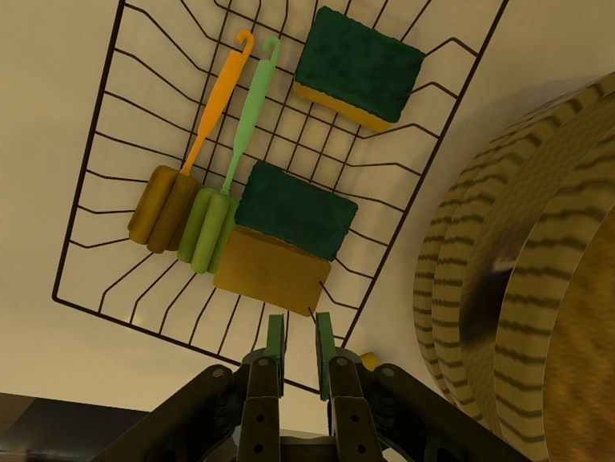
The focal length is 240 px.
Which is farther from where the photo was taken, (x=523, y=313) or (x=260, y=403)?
(x=523, y=313)

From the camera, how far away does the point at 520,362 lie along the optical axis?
0.535ft

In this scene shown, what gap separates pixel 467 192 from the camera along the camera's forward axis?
0.747 feet

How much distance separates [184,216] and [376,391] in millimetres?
222

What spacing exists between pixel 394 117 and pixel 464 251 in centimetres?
13.4

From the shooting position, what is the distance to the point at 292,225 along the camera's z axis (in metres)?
0.237

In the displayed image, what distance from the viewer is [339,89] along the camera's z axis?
22.2 centimetres

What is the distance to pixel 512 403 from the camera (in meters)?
0.172

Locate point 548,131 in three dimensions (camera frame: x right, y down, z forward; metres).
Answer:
(0.183, -0.078, 0.204)

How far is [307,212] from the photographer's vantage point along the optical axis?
236 mm

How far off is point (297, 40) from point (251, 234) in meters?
0.204

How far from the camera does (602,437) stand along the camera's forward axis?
198mm

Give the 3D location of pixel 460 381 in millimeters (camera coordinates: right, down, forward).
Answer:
(130, 132, 225)

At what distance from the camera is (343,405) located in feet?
0.265

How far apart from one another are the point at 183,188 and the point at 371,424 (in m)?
0.223

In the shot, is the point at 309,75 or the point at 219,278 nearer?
the point at 309,75

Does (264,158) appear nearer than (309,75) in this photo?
No
